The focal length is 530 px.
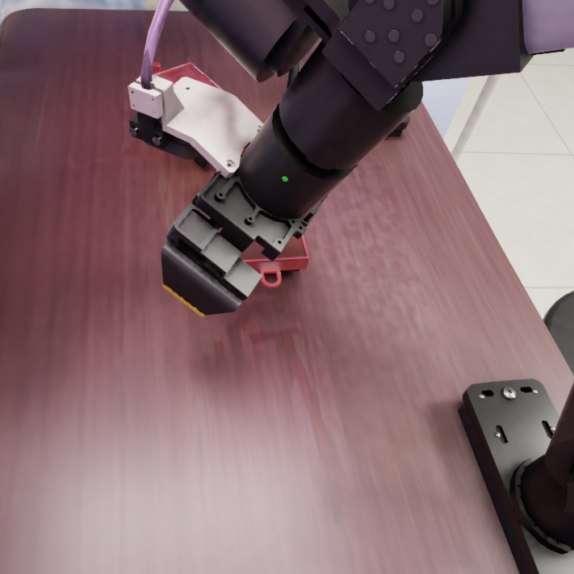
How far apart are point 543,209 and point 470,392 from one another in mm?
1559

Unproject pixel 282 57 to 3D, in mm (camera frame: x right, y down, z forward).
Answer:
(-2, -113, 265)

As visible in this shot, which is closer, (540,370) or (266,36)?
(266,36)

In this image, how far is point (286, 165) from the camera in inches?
11.56

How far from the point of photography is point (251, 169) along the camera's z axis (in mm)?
315

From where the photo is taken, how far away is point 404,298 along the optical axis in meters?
0.54

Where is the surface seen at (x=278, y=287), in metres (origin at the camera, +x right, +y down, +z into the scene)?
(-0.009, 0.000, 0.522)

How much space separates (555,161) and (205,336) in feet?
6.16

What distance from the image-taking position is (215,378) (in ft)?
1.49

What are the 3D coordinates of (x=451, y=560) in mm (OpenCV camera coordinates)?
(119, 200, 394)

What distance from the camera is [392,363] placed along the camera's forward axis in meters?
0.49

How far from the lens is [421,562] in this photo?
39.0cm

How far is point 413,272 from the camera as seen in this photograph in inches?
21.96

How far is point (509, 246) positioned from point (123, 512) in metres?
1.55

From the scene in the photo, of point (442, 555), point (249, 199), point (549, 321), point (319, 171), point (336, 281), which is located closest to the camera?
point (319, 171)

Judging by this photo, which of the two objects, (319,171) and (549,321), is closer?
(319,171)

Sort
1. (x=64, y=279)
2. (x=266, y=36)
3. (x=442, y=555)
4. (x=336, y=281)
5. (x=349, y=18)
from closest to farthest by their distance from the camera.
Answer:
(x=349, y=18)
(x=266, y=36)
(x=442, y=555)
(x=64, y=279)
(x=336, y=281)

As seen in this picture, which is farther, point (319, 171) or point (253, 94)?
point (253, 94)

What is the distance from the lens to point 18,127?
612mm

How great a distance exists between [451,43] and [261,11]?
0.311 ft

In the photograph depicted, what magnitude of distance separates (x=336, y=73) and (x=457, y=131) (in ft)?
6.31

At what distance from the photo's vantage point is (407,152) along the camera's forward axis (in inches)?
26.62

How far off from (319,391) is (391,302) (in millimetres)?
127
